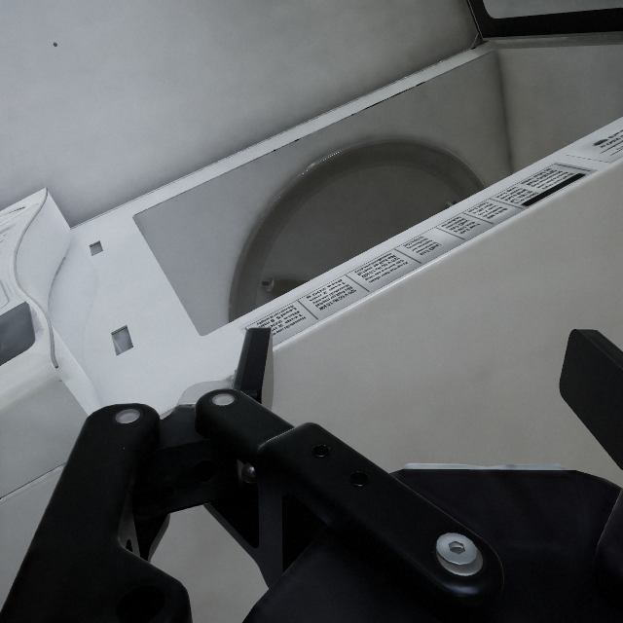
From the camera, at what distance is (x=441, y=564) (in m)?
0.071

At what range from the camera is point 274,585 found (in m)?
0.076

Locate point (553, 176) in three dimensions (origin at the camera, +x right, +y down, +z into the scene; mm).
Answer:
(110, -61, 248)

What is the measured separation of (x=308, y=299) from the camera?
22.6 centimetres

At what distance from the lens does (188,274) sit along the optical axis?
44.2cm

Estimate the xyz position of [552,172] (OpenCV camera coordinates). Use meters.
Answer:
(0.111, -0.064, 0.251)

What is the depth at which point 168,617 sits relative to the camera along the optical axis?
2.65 inches

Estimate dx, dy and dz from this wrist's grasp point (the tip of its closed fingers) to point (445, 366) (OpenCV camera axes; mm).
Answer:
(28, 16, 70)

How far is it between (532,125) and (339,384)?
37.9 centimetres

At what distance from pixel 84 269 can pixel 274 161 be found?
173mm

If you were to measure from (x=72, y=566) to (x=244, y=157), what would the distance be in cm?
40.4

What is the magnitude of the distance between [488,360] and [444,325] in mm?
36

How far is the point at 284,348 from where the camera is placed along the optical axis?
0.203m

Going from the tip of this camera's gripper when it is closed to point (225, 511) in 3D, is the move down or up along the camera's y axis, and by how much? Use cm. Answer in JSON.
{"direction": "down", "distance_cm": 3.4}

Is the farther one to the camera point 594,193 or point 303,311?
point 594,193

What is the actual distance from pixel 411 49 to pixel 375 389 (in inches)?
15.68

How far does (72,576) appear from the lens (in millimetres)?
73

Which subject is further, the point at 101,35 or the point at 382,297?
the point at 101,35

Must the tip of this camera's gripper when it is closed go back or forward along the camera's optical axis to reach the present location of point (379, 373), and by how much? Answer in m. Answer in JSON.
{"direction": "forward", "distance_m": 0.056}

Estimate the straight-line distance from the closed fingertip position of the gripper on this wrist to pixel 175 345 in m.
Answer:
0.105

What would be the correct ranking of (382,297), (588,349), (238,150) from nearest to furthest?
(588,349)
(382,297)
(238,150)

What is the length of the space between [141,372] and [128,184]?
0.278 meters

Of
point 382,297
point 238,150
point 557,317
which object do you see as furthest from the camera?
point 238,150

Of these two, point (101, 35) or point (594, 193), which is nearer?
point (594, 193)

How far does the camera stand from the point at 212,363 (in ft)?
0.685

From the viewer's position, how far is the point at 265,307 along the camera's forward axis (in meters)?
0.232

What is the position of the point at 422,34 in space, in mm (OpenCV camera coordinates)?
(104, -258, 508)
